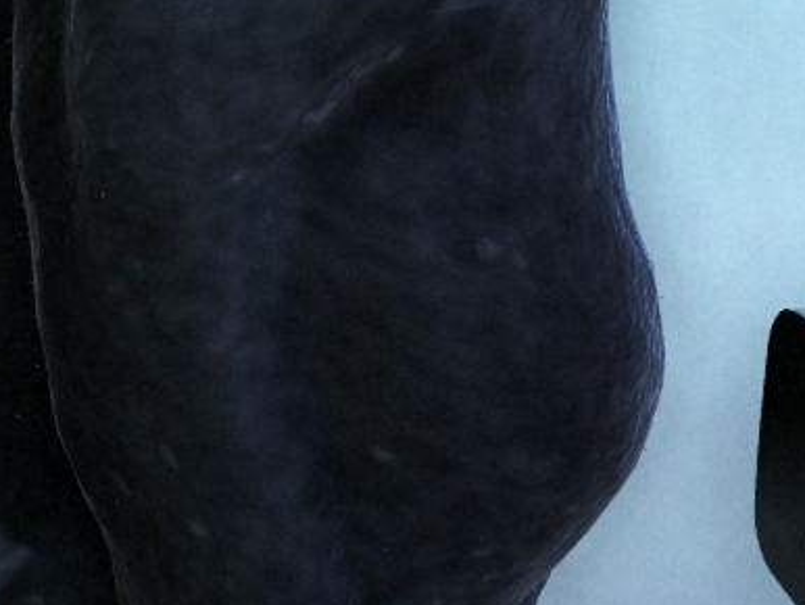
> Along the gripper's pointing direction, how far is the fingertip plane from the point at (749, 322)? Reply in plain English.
About 3.2 centimetres along the axis.
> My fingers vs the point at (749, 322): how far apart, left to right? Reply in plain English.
I'd say 6.0 centimetres right.
